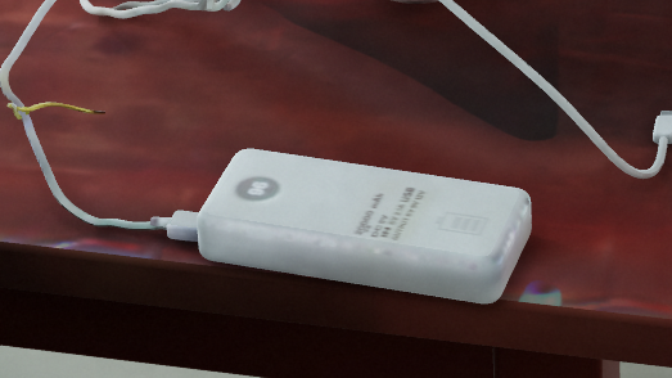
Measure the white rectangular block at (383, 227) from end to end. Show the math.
Real size ≈ 15.3 cm
Edges: (207, 199), (522, 249)
Apparent size = √((522 - 207)² + (249 - 199)²) = 319 px
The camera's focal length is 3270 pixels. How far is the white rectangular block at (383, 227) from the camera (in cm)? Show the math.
Distance = focal length × real size / apparent size = 3270 × 15.3 / 319 = 156.8 cm
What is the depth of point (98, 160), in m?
1.639
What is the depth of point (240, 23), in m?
1.746
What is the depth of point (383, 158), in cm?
163.1
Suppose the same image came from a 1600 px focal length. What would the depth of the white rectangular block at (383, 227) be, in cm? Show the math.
Distance = focal length × real size / apparent size = 1600 × 15.3 / 319 = 76.7 cm
